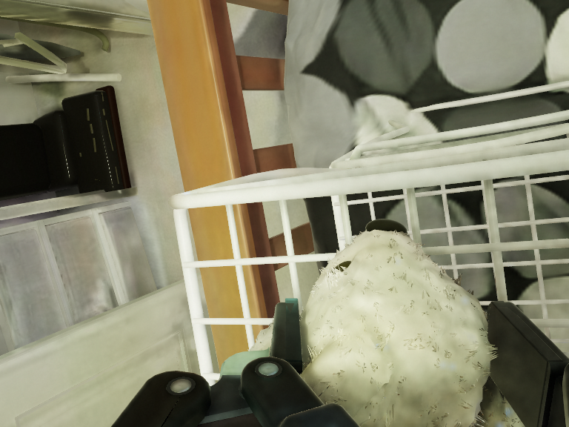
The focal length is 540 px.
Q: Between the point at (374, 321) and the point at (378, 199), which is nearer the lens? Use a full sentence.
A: Of the point at (378, 199) and the point at (374, 321), the one in front from the camera's view is the point at (374, 321).
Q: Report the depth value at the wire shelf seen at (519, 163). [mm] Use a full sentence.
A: The depth of the wire shelf seen at (519, 163) is 162 millimetres.
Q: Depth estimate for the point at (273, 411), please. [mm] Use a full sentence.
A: The z-distance from the camera to the point at (273, 411) is 103 millimetres.
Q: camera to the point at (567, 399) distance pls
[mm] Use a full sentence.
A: The estimated depth of the point at (567, 399) from the camera is 110 millimetres.
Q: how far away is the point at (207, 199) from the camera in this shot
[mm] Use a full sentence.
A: The estimated depth of the point at (207, 199) from the camera is 218 millimetres.
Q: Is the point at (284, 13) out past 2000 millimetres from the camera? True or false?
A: false
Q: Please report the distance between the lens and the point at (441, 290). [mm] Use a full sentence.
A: The point at (441, 290) lies at roughly 146 millimetres from the camera.
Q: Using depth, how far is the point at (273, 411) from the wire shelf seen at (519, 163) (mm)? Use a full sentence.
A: Between the point at (273, 411) and the wire shelf seen at (519, 163), the distance is 108 millimetres.
